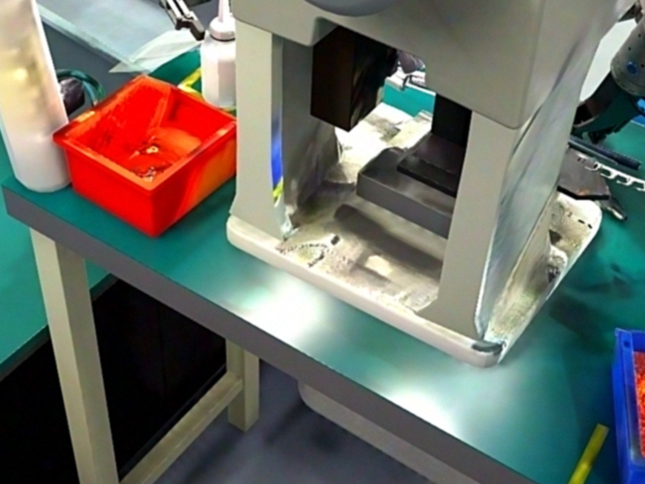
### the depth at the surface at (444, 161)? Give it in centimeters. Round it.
114 cm

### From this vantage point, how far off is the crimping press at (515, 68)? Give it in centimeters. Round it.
83 cm

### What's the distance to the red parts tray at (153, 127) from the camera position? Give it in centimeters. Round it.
127 cm

